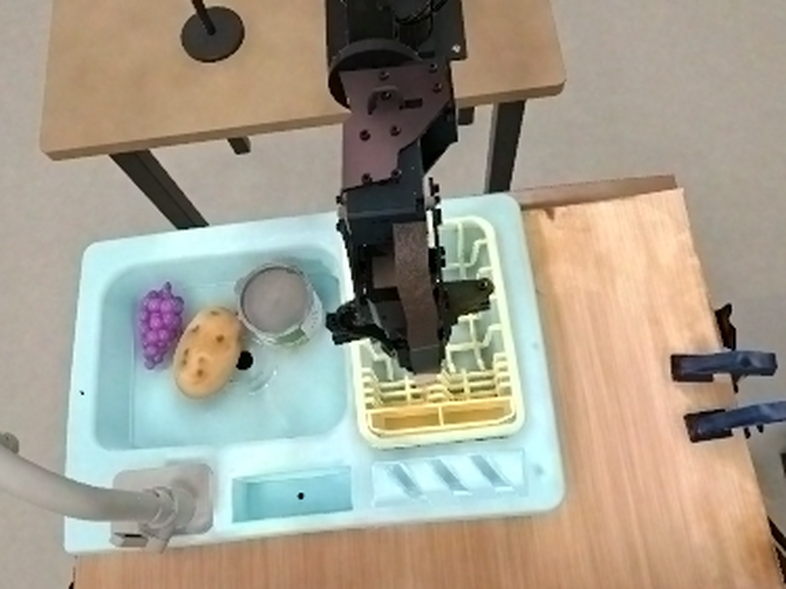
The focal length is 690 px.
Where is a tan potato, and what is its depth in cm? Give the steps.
Pixel: (216, 331)
Opposite edges: (188, 398), (226, 309)
Size in the image = sqrt((226 - 188)**2 + (398 - 309)**2) = 97 px
True size ~ 8.3 cm
Distance = focal length * true size / size in the image = 690 * 8.3 / 97 = 59.0 cm
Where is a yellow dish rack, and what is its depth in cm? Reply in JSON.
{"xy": [444, 427], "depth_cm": 52.2}
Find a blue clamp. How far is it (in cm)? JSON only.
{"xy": [699, 427], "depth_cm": 57.5}
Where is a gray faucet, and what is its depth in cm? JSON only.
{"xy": [164, 502], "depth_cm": 46.8}
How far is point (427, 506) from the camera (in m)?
0.510
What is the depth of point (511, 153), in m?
1.004
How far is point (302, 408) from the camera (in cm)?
60.4
